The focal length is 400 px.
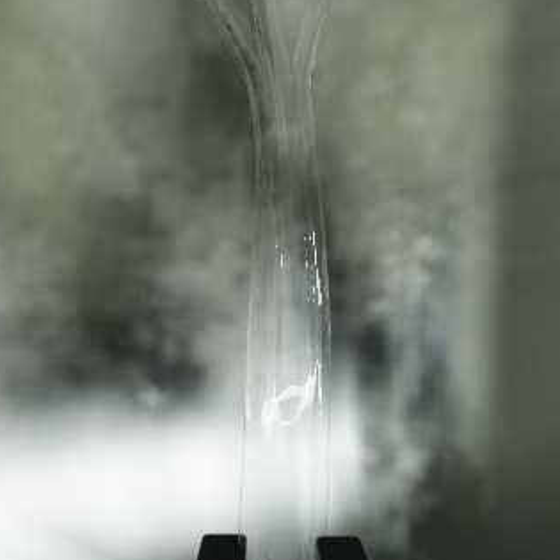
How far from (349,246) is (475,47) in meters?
0.043

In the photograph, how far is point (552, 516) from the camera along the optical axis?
75 millimetres

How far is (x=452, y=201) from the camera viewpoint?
0.308ft

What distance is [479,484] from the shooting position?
9.1cm

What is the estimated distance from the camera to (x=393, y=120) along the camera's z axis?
0.100m

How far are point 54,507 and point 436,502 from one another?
0.097 metres

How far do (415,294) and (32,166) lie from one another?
88 millimetres

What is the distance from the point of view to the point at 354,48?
0.102 m

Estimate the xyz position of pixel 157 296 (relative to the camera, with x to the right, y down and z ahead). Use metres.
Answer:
(-0.029, 0.006, 0.094)

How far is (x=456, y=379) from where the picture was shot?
9.4 cm

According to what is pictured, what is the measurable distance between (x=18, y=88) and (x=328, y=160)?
0.066 meters

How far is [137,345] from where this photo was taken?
9.3 cm

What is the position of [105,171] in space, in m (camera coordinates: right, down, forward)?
(-0.038, -0.021, 0.092)

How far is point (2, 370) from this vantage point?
0.272 ft

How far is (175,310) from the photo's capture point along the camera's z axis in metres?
0.096

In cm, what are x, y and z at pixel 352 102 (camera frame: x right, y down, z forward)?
(1.6, -3.7, 10.3)

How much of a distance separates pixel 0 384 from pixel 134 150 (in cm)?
5.9

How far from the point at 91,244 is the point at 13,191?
0.017 meters
